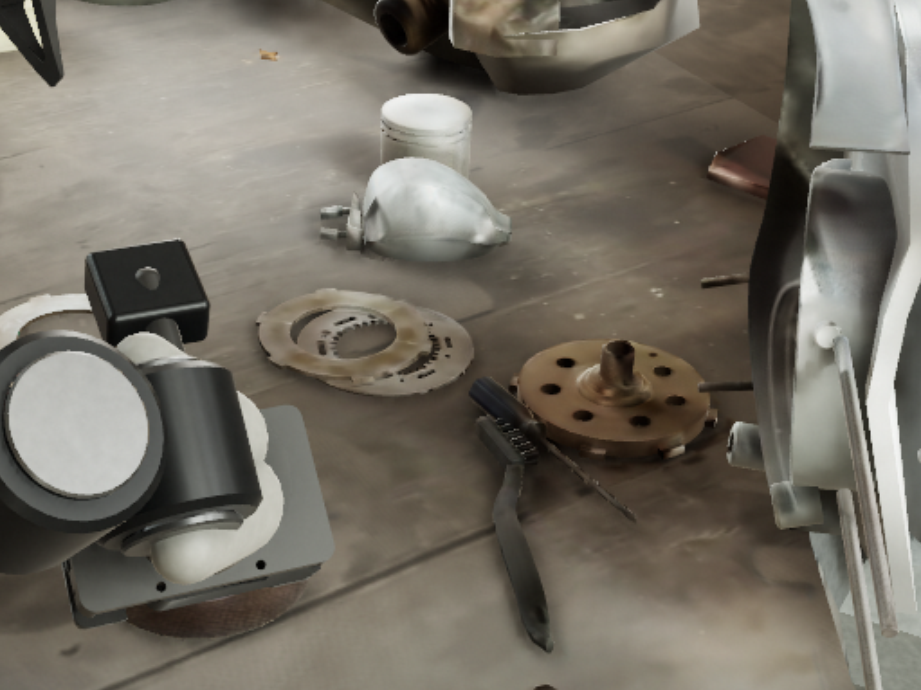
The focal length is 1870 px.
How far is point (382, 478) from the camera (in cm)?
94.2
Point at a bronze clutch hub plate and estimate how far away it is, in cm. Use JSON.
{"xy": [631, 400], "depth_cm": 99.1}
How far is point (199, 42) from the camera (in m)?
1.455
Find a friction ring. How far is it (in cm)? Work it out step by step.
Location: (413, 343)
Opposite edges: (259, 327), (432, 345)
Span in pixels = √((432 − 259)² + (345 − 327)²) = 174 px
Physical span ≈ 9.9 cm
Depth = focal length × physical span ÷ span in pixels = 1870 × 9.9 ÷ 174 = 106.4 cm
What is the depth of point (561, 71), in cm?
128.6
